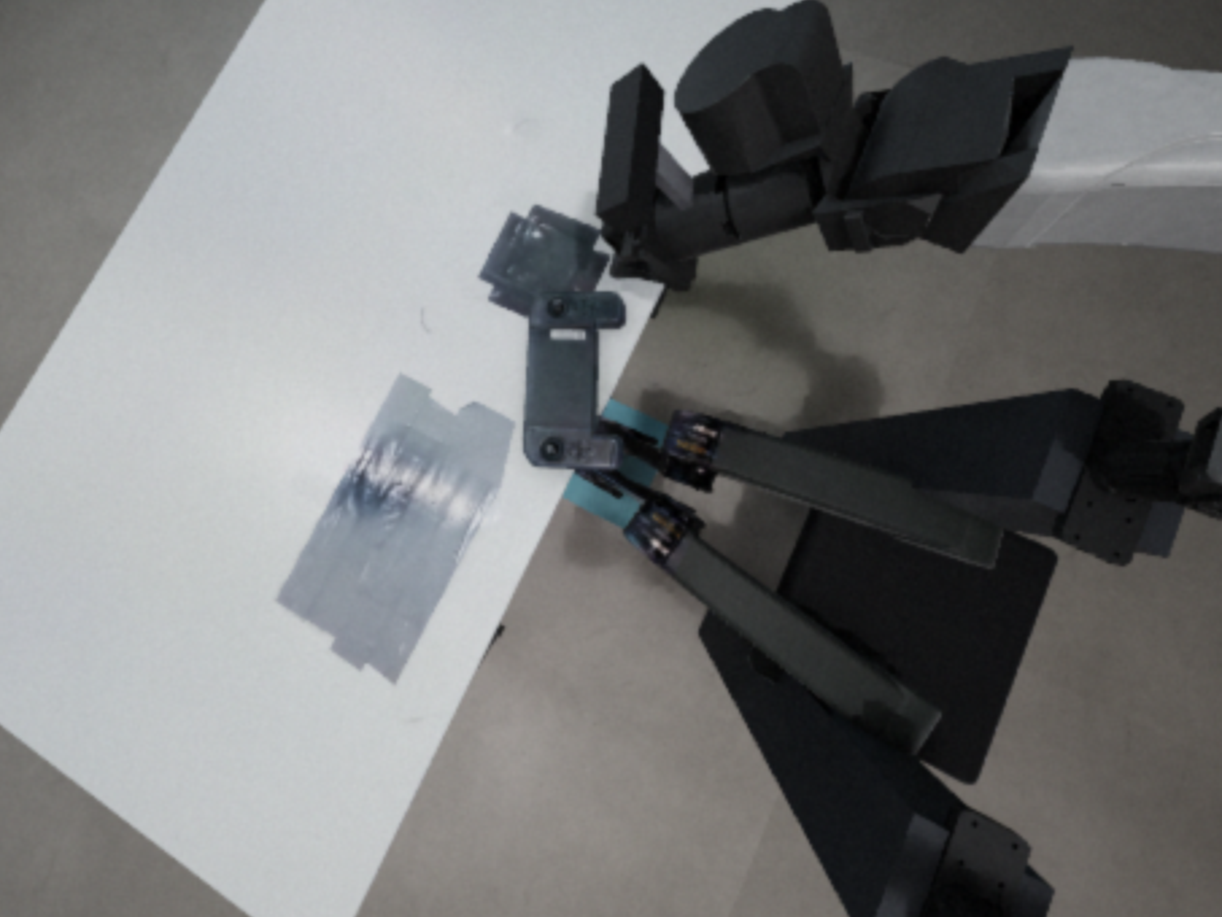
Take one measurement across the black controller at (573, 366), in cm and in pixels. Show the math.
True size ≈ 21.7 cm
Edges: (572, 469), (575, 291)
Apparent size = √((575 − 572)² + (469 − 291)²) = 178 px
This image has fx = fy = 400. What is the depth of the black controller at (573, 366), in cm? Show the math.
Distance from the camera = focal length × true size ÷ apparent size = 400 × 21.7 ÷ 178 = 48.8 cm
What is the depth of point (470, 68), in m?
0.586
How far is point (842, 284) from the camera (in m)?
1.251
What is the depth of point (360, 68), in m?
0.603
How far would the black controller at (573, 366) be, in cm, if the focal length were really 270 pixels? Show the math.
Distance from the camera = focal length × true size ÷ apparent size = 270 × 21.7 ÷ 178 = 32.9 cm
